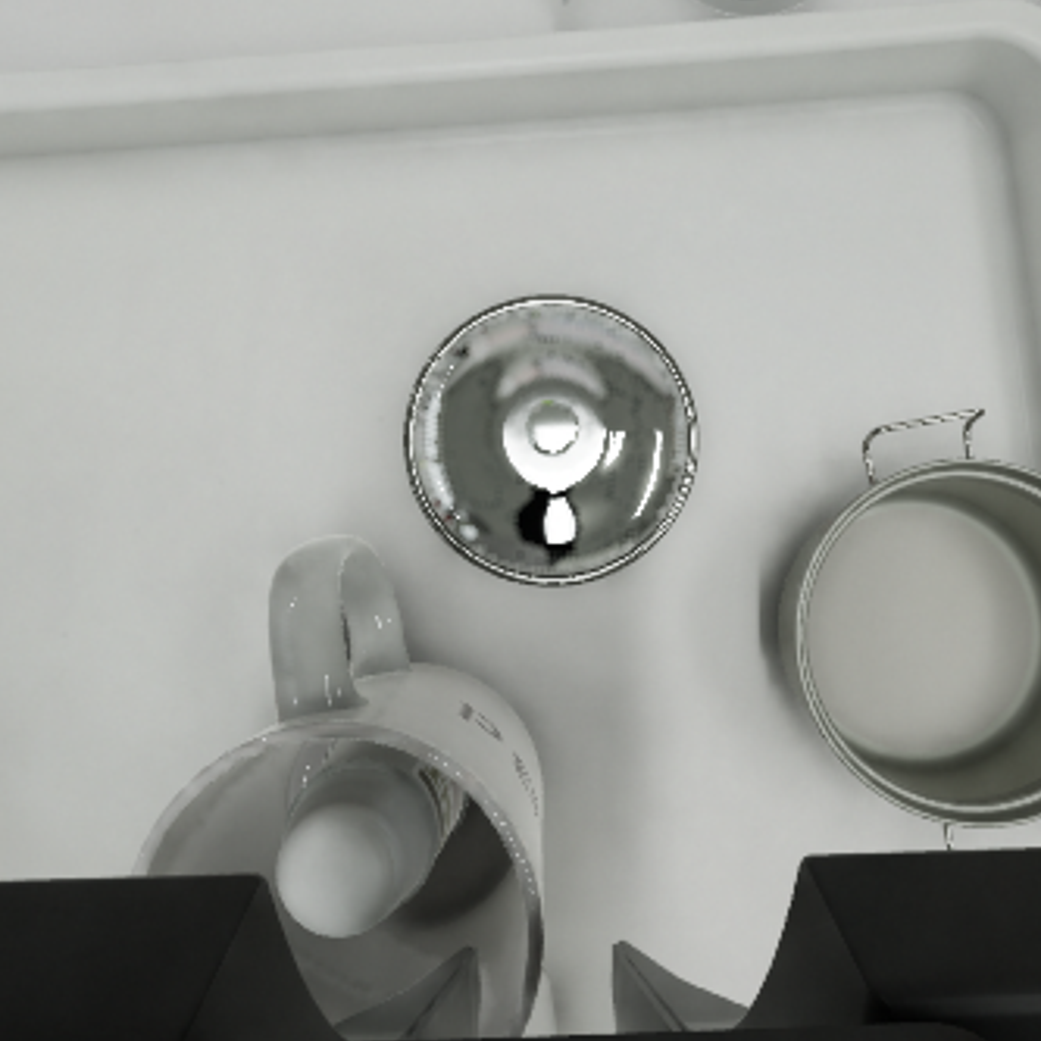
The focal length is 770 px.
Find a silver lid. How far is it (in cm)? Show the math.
Position in the image: (601, 476)
Endpoints: (447, 337), (653, 543)
Apparent size = sqrt((653 - 447)^2 + (543 - 337)^2) = 291 px
Actual size ≈ 9.4 cm
Distance = focal length * actual size / apparent size = 770 * 9.4 / 291 = 24.9 cm
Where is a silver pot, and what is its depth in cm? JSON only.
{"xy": [1020, 708], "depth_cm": 24.5}
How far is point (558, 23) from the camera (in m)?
0.27
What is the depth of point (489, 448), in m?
0.24
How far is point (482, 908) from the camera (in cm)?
22.5
